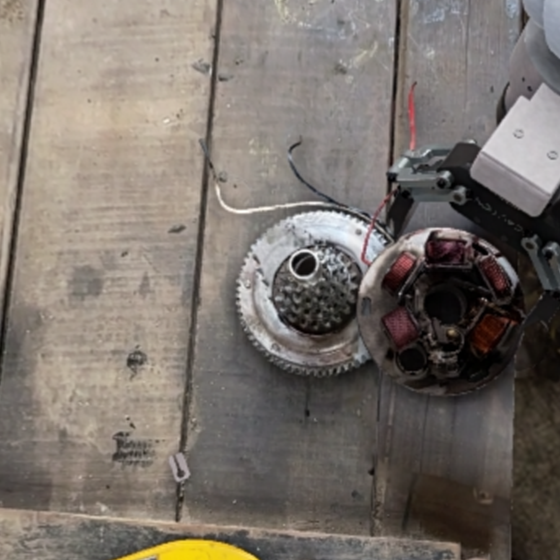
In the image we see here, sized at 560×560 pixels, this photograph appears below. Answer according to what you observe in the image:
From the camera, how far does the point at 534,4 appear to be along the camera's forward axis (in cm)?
66.2

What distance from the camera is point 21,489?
0.98m

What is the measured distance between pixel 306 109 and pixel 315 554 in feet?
1.08

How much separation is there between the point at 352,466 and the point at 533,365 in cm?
60.3

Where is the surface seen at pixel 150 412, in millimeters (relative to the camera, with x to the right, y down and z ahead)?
(-93, 95, 978)

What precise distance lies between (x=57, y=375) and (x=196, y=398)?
4.10 inches

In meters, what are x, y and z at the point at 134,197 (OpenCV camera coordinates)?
(-0.109, -0.062, 1.022)

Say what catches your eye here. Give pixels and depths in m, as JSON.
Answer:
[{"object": "dark motor stator", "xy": [502, 311], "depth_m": 0.925}, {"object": "yellow utility knife", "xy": [166, 555], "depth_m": 0.919}]

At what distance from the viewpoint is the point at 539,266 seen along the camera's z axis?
816mm

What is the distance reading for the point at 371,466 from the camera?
0.95 metres

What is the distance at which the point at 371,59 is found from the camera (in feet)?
3.36

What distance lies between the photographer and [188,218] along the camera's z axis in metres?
1.01

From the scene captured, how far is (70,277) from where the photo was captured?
3.322ft

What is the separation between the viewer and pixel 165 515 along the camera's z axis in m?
0.96
